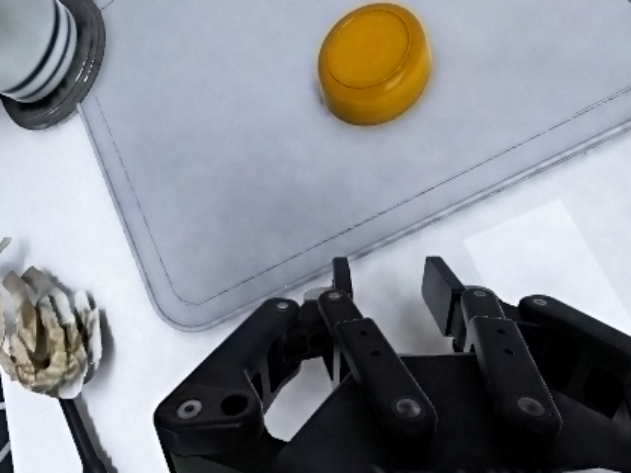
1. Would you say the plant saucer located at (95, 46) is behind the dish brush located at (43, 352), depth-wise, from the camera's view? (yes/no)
Yes.
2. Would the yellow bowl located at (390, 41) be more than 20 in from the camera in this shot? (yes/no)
No.
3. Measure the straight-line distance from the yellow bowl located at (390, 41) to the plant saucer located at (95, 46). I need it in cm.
The distance is about 28.5 cm.
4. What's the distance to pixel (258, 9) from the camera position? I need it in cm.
Approximately 31.0 cm.
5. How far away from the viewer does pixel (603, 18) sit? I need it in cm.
The camera is 21.6 cm from pixel (603, 18).
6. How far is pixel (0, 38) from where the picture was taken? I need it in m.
Looks like 0.309 m.
